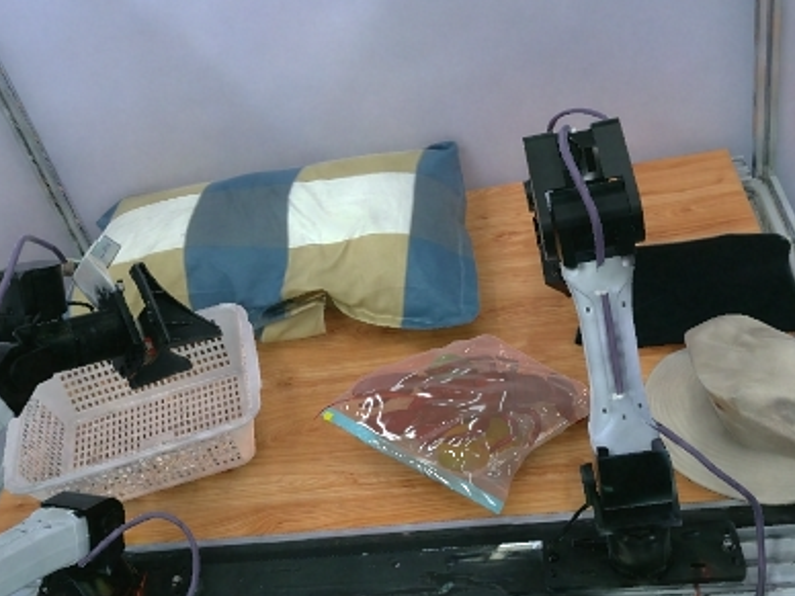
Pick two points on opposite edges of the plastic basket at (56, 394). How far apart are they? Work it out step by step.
Physical size ≈ 35.8 cm
Edges: (4, 453), (259, 375)
Apparent size = sqrt((259 - 4)^2 + (453 - 375)^2) = 267 px
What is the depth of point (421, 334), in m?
1.402
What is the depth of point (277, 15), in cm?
149.3
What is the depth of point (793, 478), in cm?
102.7
